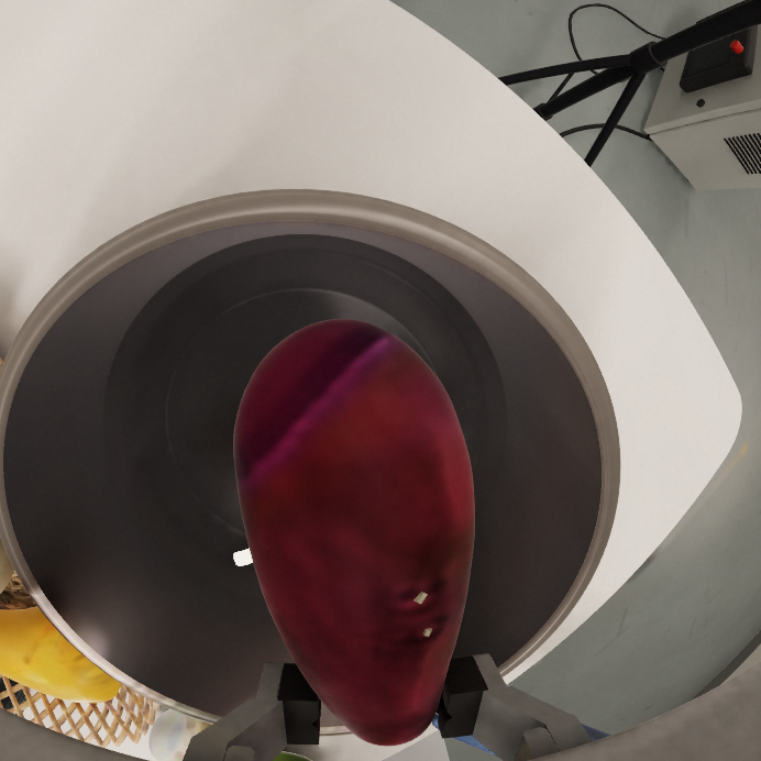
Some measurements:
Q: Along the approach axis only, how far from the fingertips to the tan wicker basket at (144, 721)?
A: About 4.9 cm.
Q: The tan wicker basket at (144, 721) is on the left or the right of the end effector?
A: Left.
